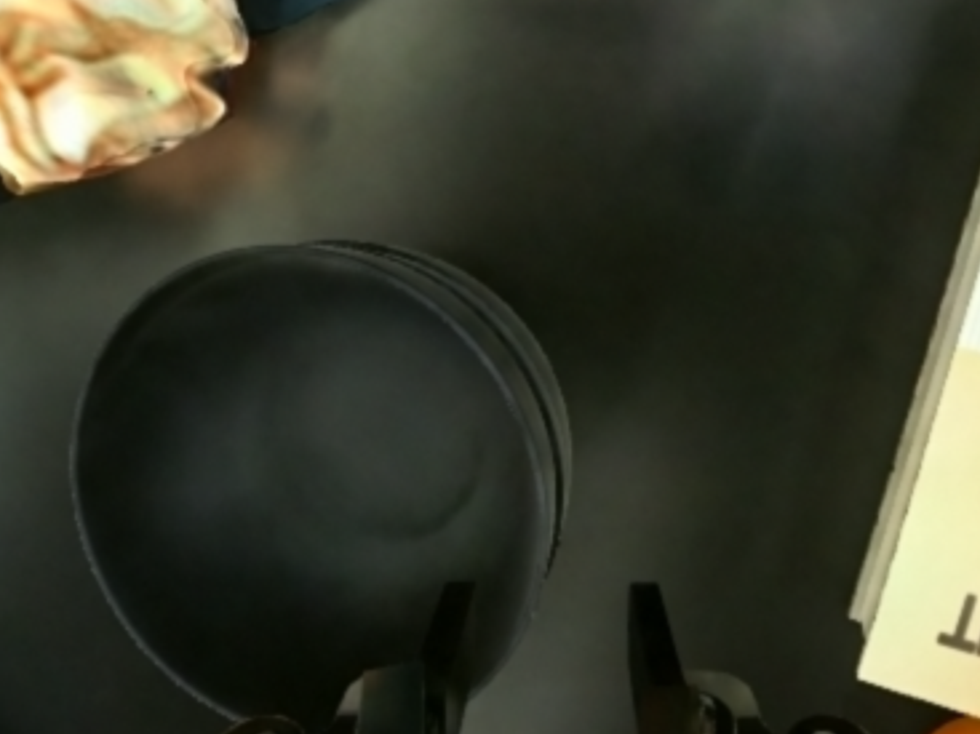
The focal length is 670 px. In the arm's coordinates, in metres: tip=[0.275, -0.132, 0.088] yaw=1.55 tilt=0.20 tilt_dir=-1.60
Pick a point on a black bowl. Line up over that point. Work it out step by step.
Black bowl: at (519, 353)
Where the gripper would land: (626, 424)
Gap right in the image: about -0.027 m
Gap up in the image: about 0.047 m
Image right, in the arm's axes = (cos(yaw), sin(yaw)) = (cos(1.55), sin(1.55)) = (0.021, 1.000)
Image up, in the arm's axes = (-sin(yaw), cos(yaw)) = (-1.000, 0.021)
Move = gap right * image right + gap up * image up = -0.027 * (0.021, 1.000) + 0.047 * (-1.000, 0.021) = (-0.048, -0.026) m
Target = tip + move = (0.275, -0.132) + (-0.048, -0.026) = (0.227, -0.158) m
Distance to move = sqrt((-0.048)^2 + (-0.026)^2) = 0.055 m
Lined up before moving (within 0.02 m)? 0.055 >= 0.02, so no
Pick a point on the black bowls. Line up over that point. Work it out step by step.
Black bowls: at (522, 334)
Where the gripper would land: (626, 424)
Gap right in the image: about -0.032 m
Gap up in the image: about 0.050 m
Image right, in the arm's axes = (cos(yaw), sin(yaw)) = (cos(1.55), sin(1.55)) = (0.021, 1.000)
Image up, in the arm's axes = (-sin(yaw), cos(yaw)) = (-1.000, 0.021)
Move = gap right * image right + gap up * image up = -0.032 * (0.021, 1.000) + 0.050 * (-1.000, 0.021) = (-0.051, -0.031) m
Target = tip + move = (0.275, -0.132) + (-0.051, -0.031) = (0.224, -0.163) m
Distance to move = sqrt((-0.051)^2 + (-0.031)^2) = 0.060 m
Lined up before moving (within 0.02 m)? 0.060 >= 0.02, so no
